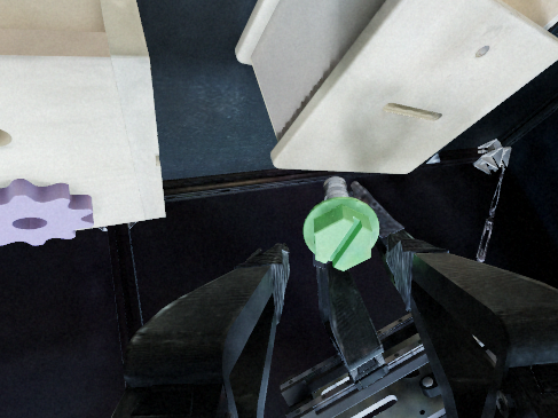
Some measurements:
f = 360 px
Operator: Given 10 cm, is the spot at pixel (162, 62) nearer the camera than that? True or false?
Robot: false
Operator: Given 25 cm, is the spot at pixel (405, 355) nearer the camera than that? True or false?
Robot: true
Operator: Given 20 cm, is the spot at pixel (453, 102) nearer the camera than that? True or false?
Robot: false
